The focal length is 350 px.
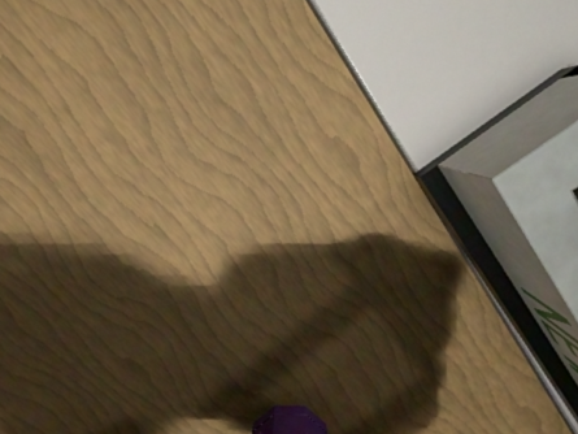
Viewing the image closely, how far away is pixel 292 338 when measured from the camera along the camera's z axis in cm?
12.7

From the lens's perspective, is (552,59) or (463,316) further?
(463,316)

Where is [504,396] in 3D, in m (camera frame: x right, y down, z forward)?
(0.083, 0.069, 0.133)

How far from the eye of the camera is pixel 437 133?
0.361 feet

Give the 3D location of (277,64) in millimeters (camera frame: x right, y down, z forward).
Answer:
(-3, -45, 105)

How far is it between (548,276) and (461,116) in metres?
0.053

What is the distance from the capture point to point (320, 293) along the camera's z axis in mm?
123

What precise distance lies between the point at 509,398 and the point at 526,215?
0.095 m

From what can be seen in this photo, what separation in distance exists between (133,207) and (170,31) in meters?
0.054

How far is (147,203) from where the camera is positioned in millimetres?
116

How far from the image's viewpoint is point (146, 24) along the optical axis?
0.103 m

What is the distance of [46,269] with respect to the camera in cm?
12.2

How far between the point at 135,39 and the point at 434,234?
0.359ft

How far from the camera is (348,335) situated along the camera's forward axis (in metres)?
0.127

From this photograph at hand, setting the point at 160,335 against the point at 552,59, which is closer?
the point at 552,59

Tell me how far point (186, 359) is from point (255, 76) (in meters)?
0.101

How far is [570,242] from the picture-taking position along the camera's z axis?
0.079 metres

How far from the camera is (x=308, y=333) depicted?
12.7cm

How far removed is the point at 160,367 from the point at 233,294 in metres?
0.041

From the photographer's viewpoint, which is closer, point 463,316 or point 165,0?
point 165,0

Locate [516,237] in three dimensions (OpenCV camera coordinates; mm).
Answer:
(55, 5, 85)
